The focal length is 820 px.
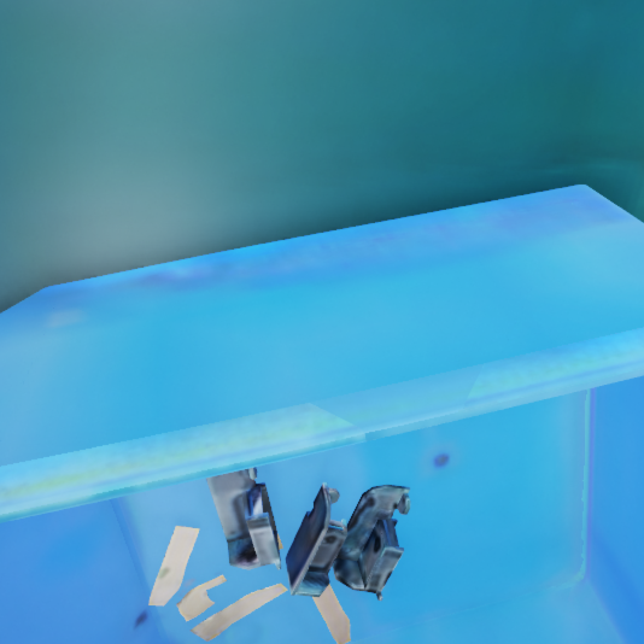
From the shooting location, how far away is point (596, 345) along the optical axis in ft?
0.305

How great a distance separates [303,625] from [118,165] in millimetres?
113

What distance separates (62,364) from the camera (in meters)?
0.118

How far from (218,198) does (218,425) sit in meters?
0.063

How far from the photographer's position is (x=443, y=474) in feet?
0.578

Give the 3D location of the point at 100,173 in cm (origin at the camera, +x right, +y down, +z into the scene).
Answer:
(-3.6, -2.5, 13.9)

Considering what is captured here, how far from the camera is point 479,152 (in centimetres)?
14.8

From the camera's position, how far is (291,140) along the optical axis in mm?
141

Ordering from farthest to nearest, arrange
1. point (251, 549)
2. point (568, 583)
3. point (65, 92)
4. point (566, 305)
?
point (568, 583) > point (251, 549) > point (65, 92) > point (566, 305)

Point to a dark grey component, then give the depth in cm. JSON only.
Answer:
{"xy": [256, 545], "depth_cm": 16.2}

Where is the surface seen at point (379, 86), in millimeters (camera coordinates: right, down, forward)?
(10, -40, 139)

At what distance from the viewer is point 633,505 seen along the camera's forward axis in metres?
0.158

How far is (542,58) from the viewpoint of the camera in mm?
141

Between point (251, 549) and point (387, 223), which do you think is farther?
point (251, 549)

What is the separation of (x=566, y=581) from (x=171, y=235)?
12.9 centimetres

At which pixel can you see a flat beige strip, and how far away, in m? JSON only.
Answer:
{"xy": [240, 609], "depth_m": 0.183}

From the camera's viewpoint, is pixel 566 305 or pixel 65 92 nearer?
pixel 566 305

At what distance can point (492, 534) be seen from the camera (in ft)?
0.616

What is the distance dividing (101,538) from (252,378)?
75 mm
